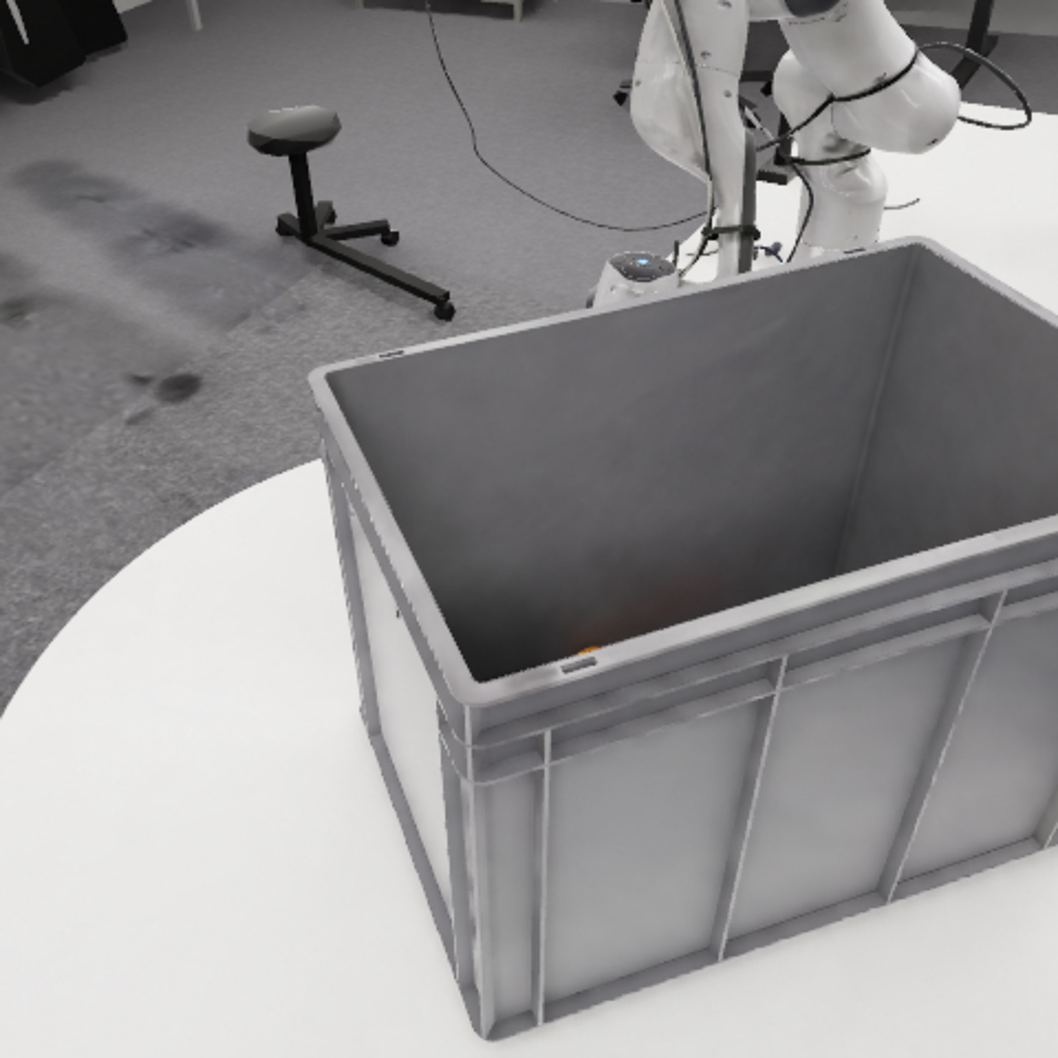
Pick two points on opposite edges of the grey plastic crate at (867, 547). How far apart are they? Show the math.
True size ≈ 57.6 cm
Edges: (681, 286), (824, 927)
Apparent size = sqrt((824 - 681)^2 + (927 - 286)^2) = 657 px
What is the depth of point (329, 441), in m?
0.905
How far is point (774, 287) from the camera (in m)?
1.000
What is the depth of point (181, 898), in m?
1.029
